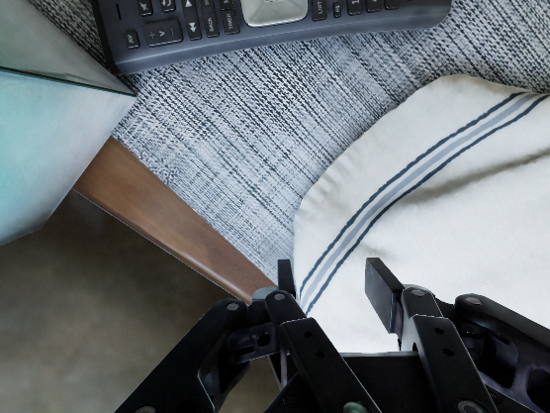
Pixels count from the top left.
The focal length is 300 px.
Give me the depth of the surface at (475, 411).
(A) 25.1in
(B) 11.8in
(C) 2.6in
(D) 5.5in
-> C
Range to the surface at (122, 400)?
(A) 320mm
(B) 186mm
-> B
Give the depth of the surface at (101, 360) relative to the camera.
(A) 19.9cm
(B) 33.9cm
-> A
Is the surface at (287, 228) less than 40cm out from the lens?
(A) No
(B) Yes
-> B
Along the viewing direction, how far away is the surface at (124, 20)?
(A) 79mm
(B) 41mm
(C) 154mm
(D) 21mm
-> C
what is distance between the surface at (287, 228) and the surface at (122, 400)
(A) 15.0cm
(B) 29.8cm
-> A
